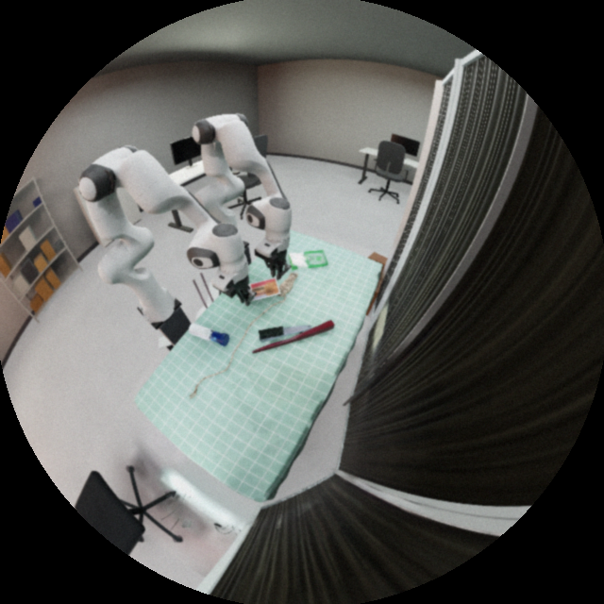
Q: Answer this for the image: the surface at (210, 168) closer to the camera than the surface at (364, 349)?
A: yes
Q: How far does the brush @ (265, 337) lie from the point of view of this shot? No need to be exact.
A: 76 cm
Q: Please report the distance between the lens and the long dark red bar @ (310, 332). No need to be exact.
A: 77 cm
